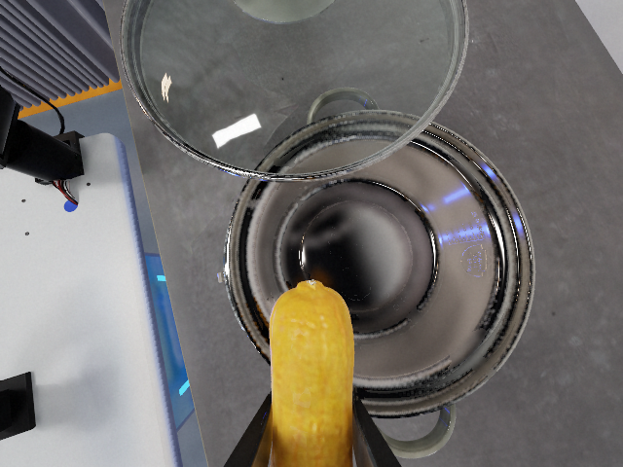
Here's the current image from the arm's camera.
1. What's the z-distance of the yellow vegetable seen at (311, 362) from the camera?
Roughly 0.084 meters
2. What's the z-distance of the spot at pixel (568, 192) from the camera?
Roughly 0.312 meters
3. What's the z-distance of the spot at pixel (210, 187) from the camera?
Roughly 0.315 meters
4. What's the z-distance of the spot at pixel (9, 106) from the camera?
Roughly 0.231 meters
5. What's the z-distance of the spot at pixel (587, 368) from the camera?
Roughly 0.275 meters
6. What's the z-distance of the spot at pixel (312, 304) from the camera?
Roughly 0.095 meters
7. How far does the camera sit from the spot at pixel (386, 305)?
Roughly 0.244 meters
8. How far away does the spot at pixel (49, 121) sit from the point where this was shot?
Roughly 1.170 meters
